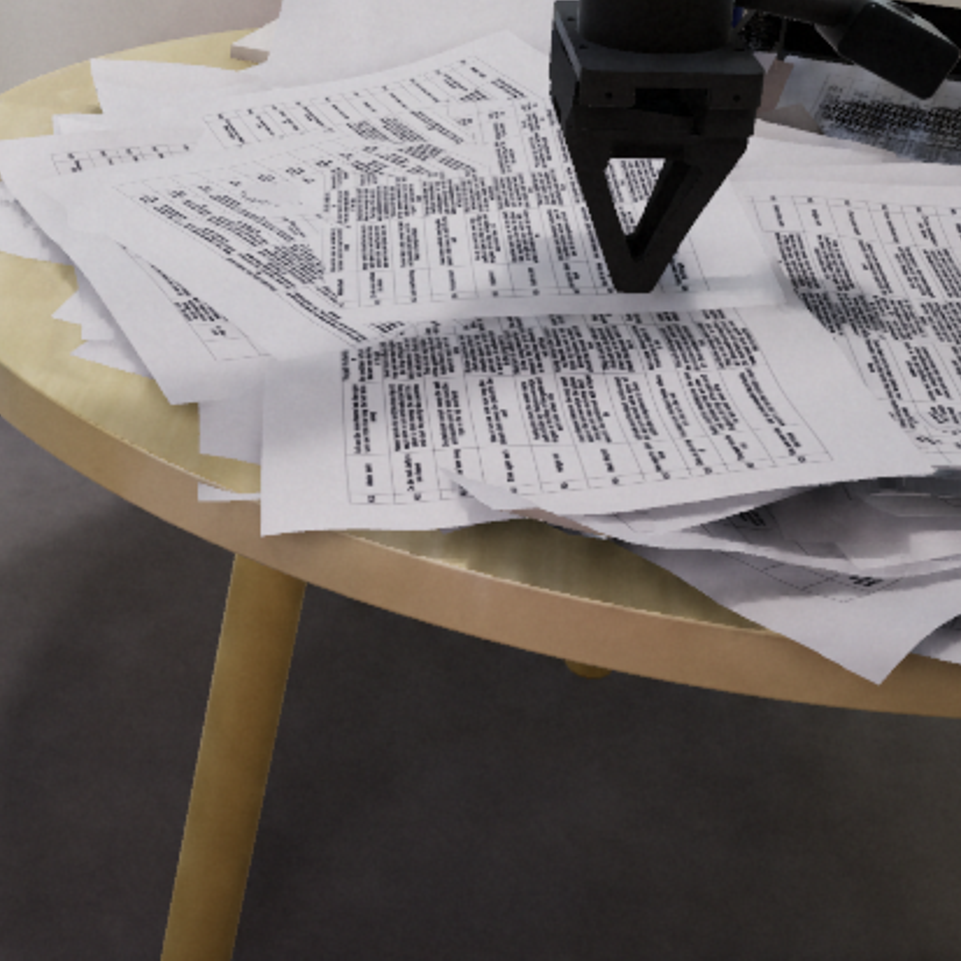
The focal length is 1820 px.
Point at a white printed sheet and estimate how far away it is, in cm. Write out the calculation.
Pixel: (671, 399)
Edges: (263, 400), (825, 329)
Size in pixels = sqrt((825 - 263)^2 + (400 - 329)^2) = 566 px
Real size: about 21.7 cm
Depth = focal length * real size / size in pixels = 1820 * 21.7 / 566 = 69.8 cm
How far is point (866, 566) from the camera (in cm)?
58.2
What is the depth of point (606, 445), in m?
0.626
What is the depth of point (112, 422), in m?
0.663
